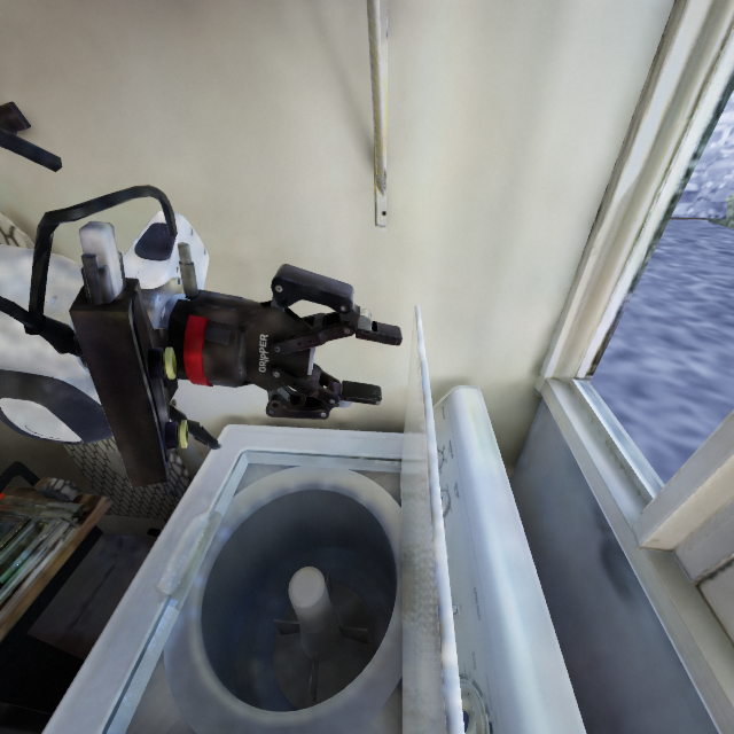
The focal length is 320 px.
Q: distance between point (14, 440) and the washer lid at (439, 695) in cm? Number only.
Answer: 167
Guess how far the washer lid at (439, 695) is from the lens. Answer in cm. Number only.
Answer: 19
which of point (728, 520) and point (549, 95) does the camera see from farther away
Answer: point (549, 95)
From where the camera sits, does point (455, 125) lie nearer than point (593, 510)?
Answer: Yes.
i need the depth for point (14, 440)
Answer in cm. Number only.
Answer: 117
I need to know which of point (578, 368) and point (240, 617) is farther from the camera.
Answer: point (240, 617)
